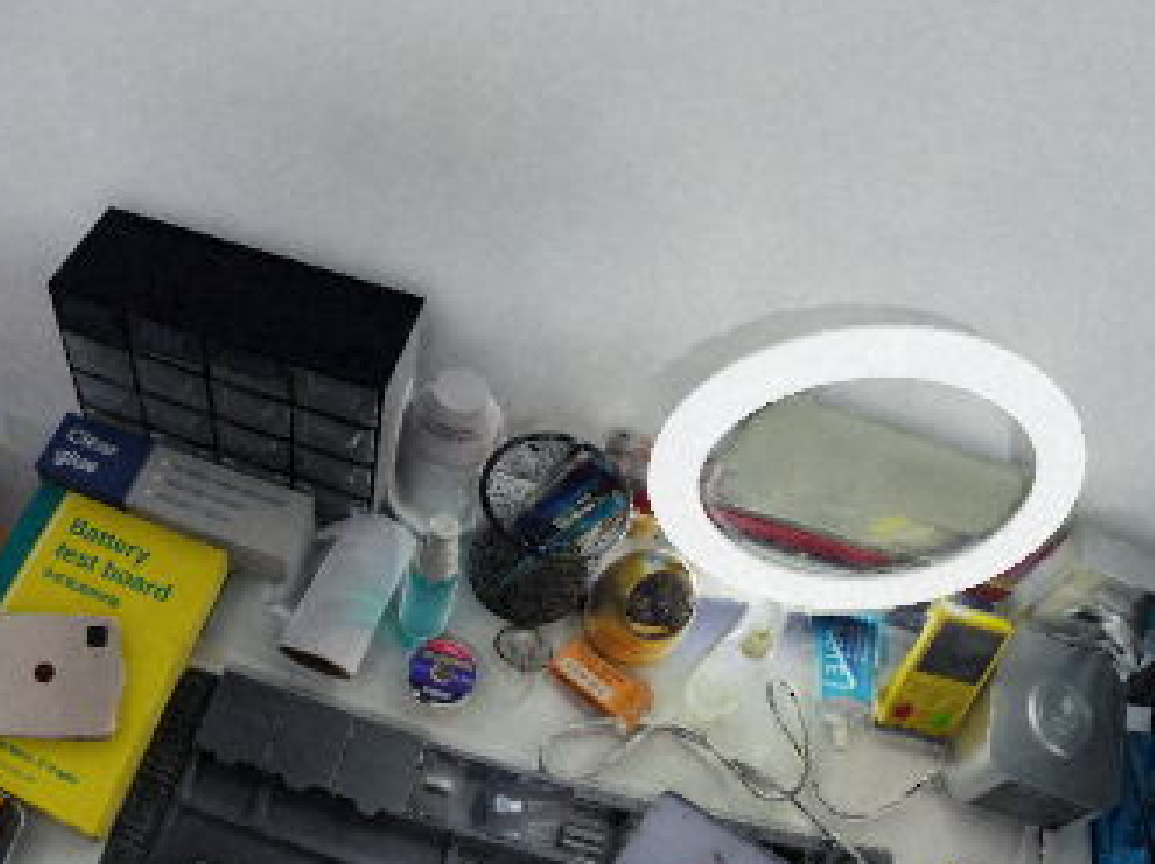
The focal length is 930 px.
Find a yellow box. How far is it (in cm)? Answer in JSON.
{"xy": [152, 582], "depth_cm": 53.3}
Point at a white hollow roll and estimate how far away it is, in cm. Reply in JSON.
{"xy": [365, 561], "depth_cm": 57.0}
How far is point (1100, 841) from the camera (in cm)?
53.4
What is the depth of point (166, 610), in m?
0.523
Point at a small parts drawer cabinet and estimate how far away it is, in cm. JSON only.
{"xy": [208, 320], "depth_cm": 51.3}
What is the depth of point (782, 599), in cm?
62.9
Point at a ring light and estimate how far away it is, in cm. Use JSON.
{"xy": [1062, 432], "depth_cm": 45.6}
